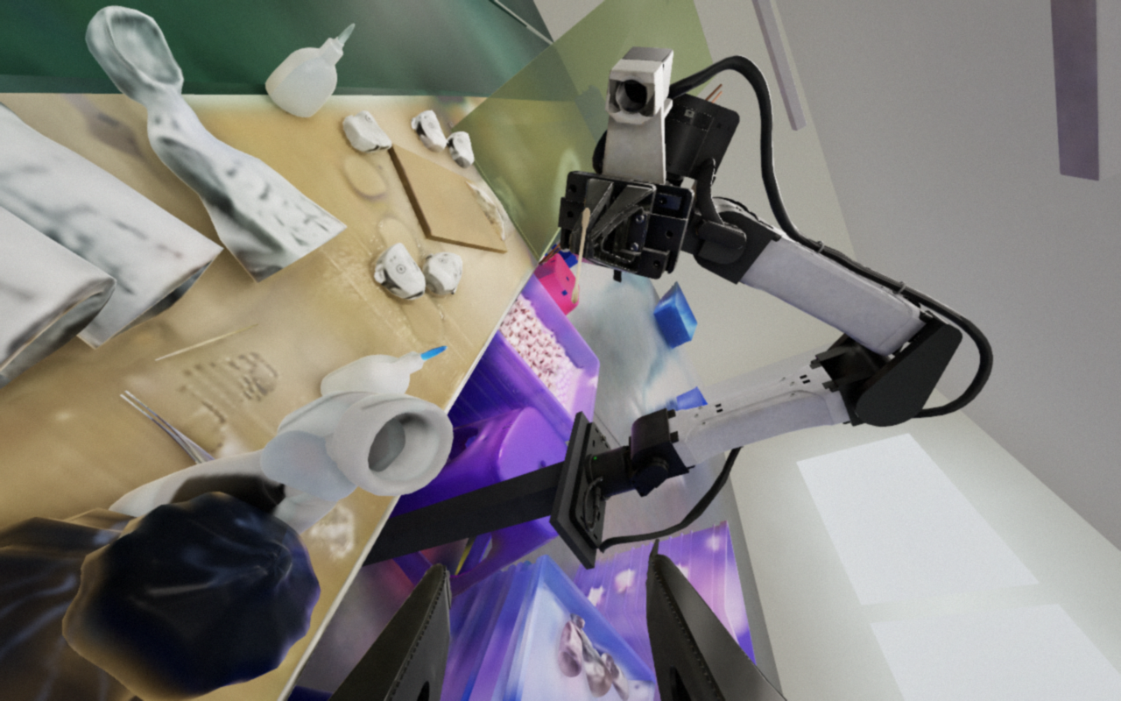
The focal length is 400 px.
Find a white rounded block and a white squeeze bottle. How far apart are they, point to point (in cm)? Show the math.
White rounded block: at (447, 272), depth ≈ 47.9 cm
White squeeze bottle: at (315, 73), depth ≈ 37.5 cm
Gap across the image ≈ 19.1 cm
Depth gap = 47.9 - 37.5 = 10.4 cm
Distance = √(gap across the image² + depth gap²) = √(19.1² + 10.4²) = 21.7 cm
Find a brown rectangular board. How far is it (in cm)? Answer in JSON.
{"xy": [468, 226], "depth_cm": 60.9}
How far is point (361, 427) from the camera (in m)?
0.127
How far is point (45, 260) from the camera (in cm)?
16.1
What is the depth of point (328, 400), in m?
0.148
